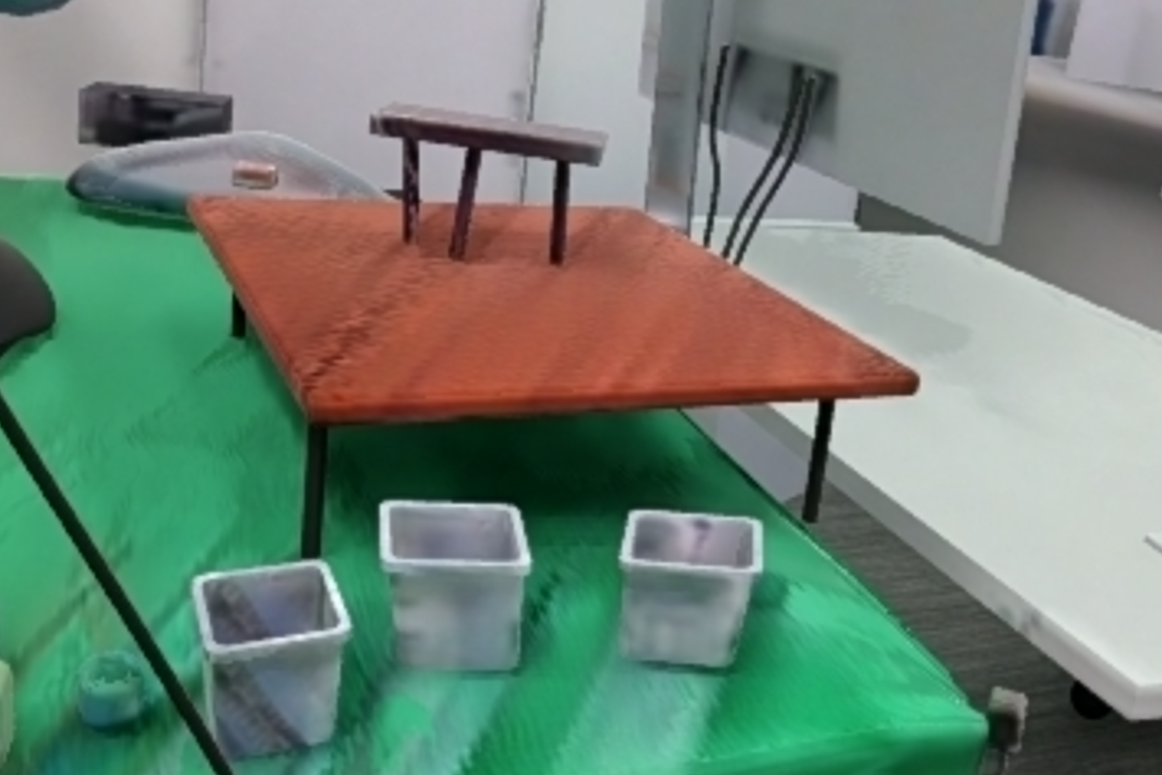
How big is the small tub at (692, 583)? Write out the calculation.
Physical span: about 6.0 cm
Opposite edges: (682, 663), (694, 513)
Span in pixels = sqrt((694 - 682)^2 + (663 - 513)^2) = 150 px
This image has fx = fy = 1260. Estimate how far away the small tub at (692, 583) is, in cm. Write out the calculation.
Depth = focal length * physical span / span in pixels = 1260 * 6.0 / 150 = 50.4 cm
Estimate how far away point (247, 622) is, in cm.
43.8
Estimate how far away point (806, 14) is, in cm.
103.3
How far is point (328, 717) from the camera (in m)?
0.42
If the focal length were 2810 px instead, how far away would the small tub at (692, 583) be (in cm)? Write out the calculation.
Depth = focal length * physical span / span in pixels = 2810 * 6.0 / 150 = 112.4 cm
